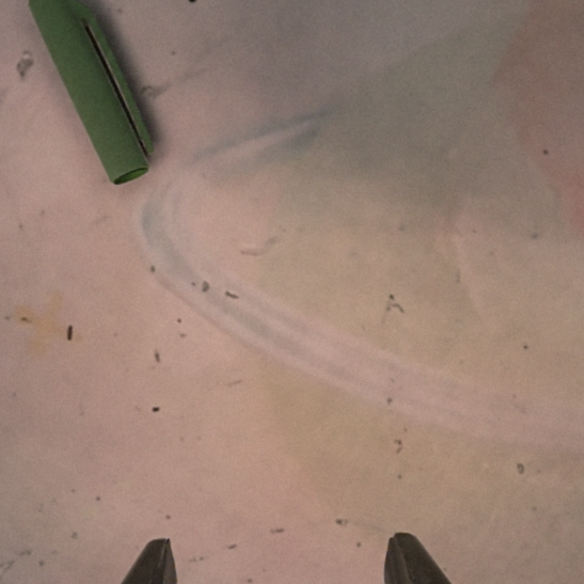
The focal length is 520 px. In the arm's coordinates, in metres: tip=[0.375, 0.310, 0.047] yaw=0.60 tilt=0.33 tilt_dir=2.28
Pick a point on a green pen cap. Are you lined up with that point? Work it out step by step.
Green pen cap: at (94, 82)
Going straight down, the gripper lands at: (284, 399)
Offset right in the image ~ -0.056 m
Offset up in the image ~ 0.101 m
Image right, in the arm's axes = (cos(yaw), sin(yaw)) = (cos(0.60), sin(0.60)) = (0.825, 0.565)
Image up, in the arm's axes = (-sin(yaw), cos(yaw)) = (-0.565, 0.825)
Move = offset right * image right + offset up * image up = -0.056 * (0.825, 0.565) + 0.101 * (-0.565, 0.825) = (-0.103, 0.052) m
Target = tip + move = (0.375, 0.310) + (-0.103, 0.052) = (0.272, 0.362) m
Length of the move = sqrt((-0.103)**2 + 0.052**2) = 0.115 m
Lined up (within 0.02 m)? 0.115 >= 0.02, so no
